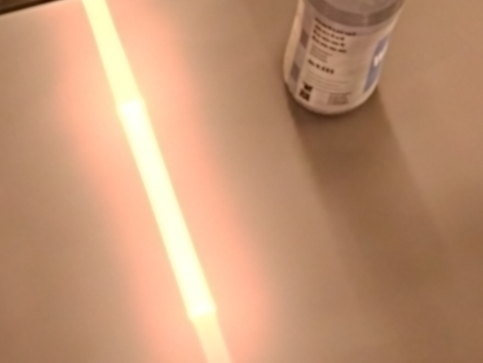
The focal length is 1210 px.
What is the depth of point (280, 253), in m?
0.793
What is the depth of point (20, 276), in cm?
77.2
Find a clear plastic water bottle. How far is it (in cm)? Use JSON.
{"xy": [328, 81], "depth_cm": 79.6}
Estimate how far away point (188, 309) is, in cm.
77.0
